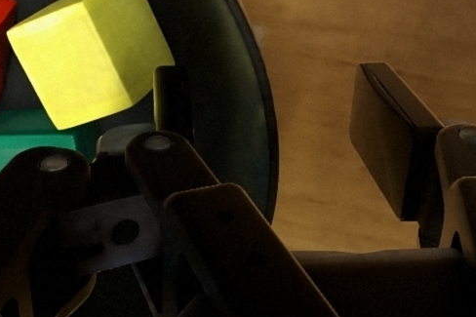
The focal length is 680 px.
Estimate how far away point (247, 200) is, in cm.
9.8
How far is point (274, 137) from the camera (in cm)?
15.0
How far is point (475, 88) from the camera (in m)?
0.203
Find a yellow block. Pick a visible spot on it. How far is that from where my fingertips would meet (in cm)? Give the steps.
Where the fingertips would meet: at (267, 97), depth ≈ 17.0 cm
Yellow block: at (98, 60), depth ≈ 19.0 cm
Ahead = object depth − fingertip depth = 19.0 − 17.0 = 2.0 cm
Right of the fingertips ≈ -4.5 cm
Down from the fingertips ≈ -1.0 cm
Total distance = √(ahead² + right² + down²) = √(2.0² + (-4.5)² + (-1.0)²) = 5.0 cm
